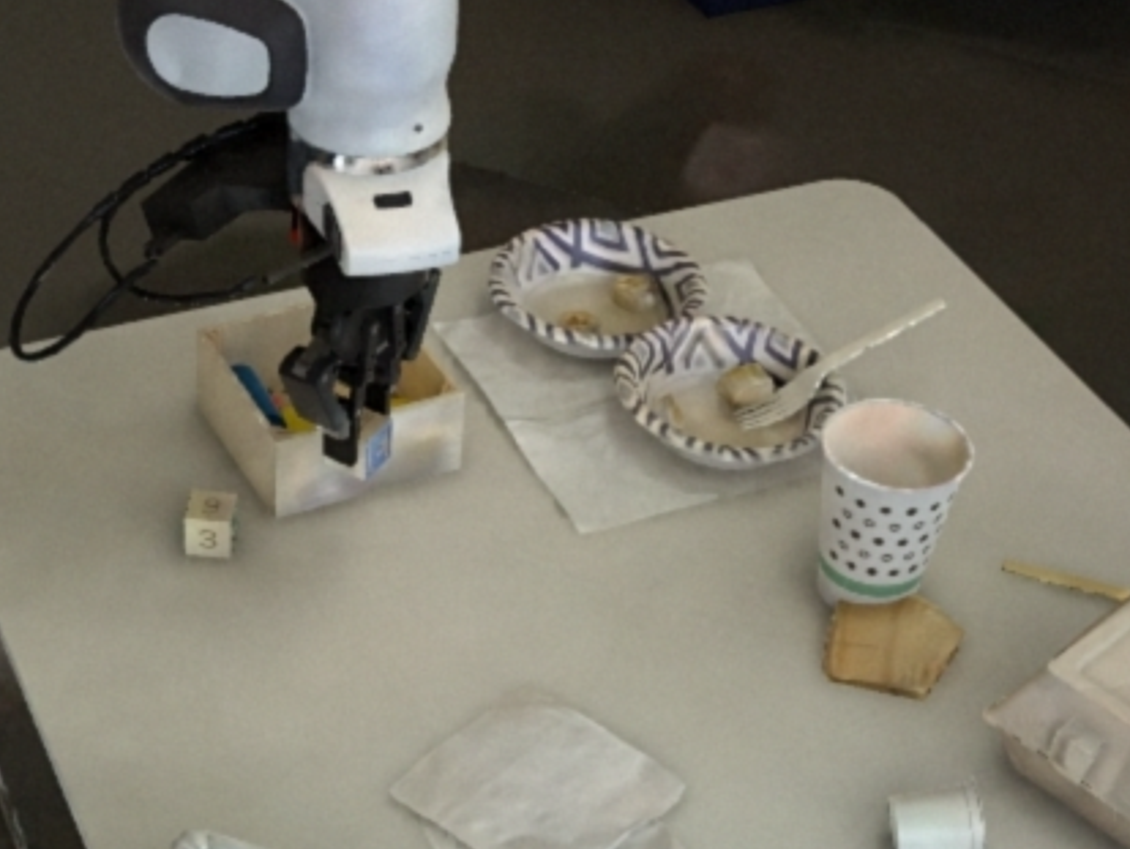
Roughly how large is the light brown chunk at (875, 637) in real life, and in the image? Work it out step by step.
True size ≈ 7.4 cm
Endpoints: (830, 628), (954, 655)
Apparent size = sqrt((954 - 830)^2 + (655 - 628)^2) = 127 px
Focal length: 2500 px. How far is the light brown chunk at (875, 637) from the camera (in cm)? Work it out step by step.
Depth = focal length * true size / apparent size = 2500 * 7.4 / 127 = 145.7 cm
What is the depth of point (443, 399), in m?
1.590
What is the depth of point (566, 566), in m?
1.561
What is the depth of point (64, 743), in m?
1.448
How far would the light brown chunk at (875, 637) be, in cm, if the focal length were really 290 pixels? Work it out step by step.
Depth = focal length * true size / apparent size = 290 * 7.4 / 127 = 16.9 cm
